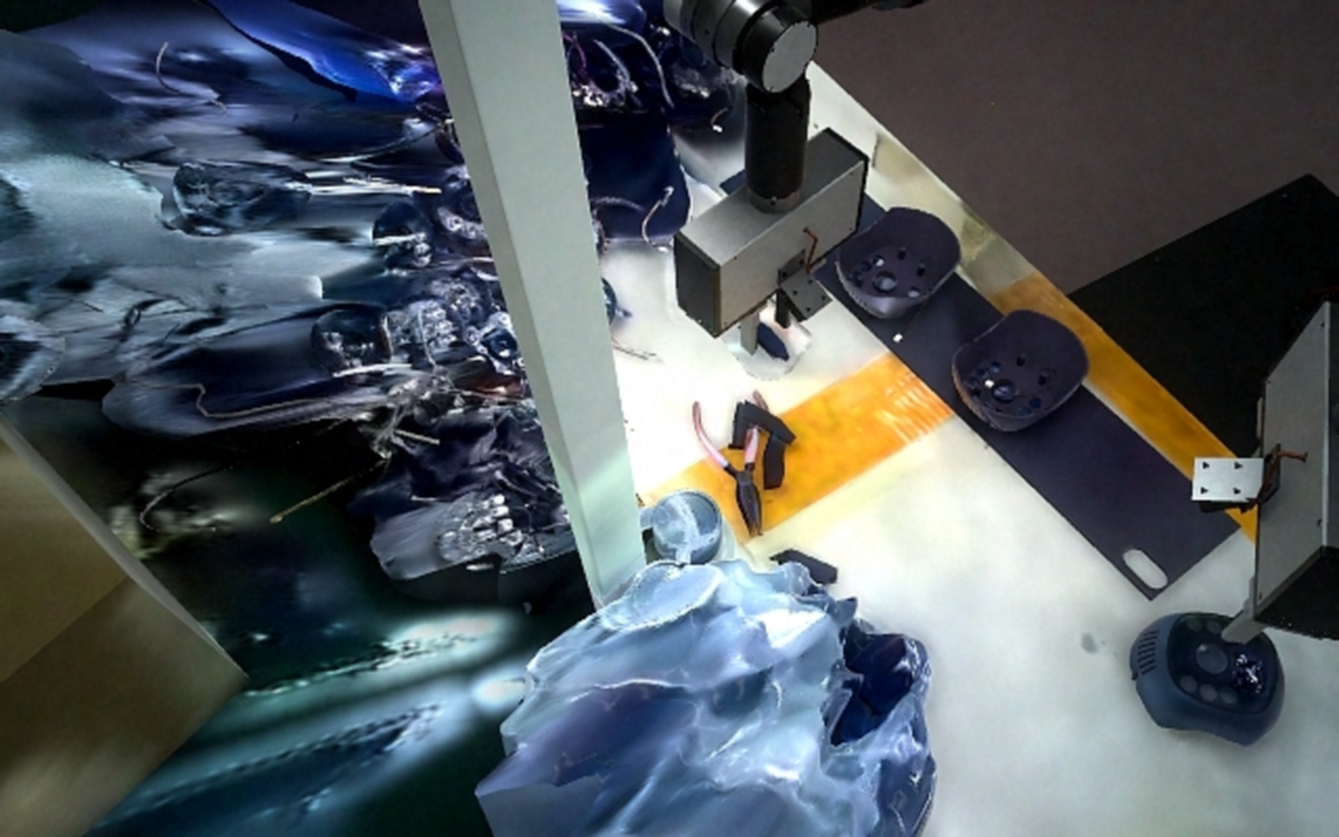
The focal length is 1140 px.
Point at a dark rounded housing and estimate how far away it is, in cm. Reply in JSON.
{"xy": [1214, 697], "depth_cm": 76.7}
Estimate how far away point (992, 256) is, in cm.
101.2
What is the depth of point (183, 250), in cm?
99.5
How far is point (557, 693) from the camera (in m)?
0.72
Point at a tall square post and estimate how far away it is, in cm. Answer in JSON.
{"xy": [513, 189], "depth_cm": 42.2}
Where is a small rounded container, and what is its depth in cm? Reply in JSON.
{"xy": [691, 511], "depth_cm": 79.3}
